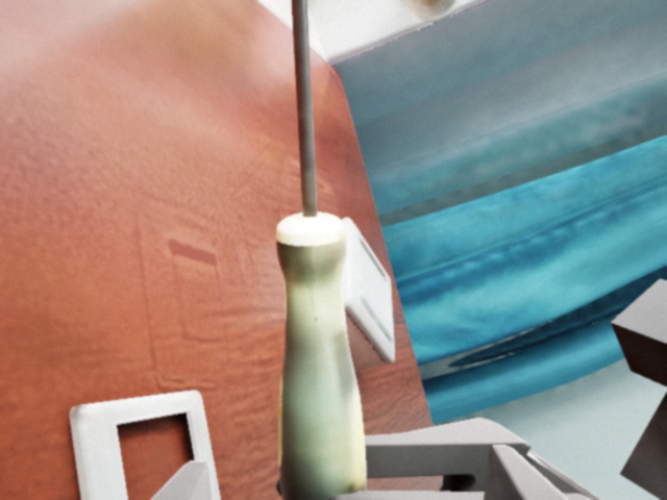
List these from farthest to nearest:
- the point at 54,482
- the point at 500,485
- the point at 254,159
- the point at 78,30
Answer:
the point at 254,159 → the point at 78,30 → the point at 54,482 → the point at 500,485

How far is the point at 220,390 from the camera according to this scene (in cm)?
37.4

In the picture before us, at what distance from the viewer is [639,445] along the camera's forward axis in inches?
8.81

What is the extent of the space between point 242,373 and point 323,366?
262 millimetres

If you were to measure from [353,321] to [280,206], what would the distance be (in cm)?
10.4

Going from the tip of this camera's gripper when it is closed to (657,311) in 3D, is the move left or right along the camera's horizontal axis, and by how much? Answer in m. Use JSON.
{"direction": "right", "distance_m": 0.100}

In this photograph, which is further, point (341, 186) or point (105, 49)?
point (341, 186)

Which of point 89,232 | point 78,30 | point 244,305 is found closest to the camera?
point 89,232

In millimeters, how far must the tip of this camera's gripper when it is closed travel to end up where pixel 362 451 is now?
51

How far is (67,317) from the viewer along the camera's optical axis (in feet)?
0.930

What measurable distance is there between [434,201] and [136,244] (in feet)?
4.361

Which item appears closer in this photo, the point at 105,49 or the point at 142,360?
the point at 142,360

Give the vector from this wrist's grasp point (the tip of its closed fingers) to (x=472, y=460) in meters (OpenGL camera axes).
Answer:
(0.038, -0.024, -0.091)

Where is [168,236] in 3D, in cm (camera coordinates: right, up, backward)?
(-8.9, 0.7, -37.0)

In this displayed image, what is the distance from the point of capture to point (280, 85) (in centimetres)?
60.3

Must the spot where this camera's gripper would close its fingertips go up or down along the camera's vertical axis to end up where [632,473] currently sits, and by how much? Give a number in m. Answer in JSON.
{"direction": "down", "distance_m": 0.035}

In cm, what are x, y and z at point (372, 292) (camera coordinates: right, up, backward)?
(3.0, -3.2, -53.0)

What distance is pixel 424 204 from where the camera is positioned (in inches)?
64.21

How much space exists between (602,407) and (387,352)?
43.24 inches

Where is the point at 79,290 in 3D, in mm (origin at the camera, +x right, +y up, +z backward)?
(-108, -17, -295)

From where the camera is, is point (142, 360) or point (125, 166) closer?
point (142, 360)

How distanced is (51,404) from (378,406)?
1.228 feet

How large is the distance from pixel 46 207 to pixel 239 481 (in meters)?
0.174

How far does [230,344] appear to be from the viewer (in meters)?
0.398

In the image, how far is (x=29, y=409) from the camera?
252 millimetres

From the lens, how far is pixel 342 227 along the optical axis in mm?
144

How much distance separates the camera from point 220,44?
1.667 ft
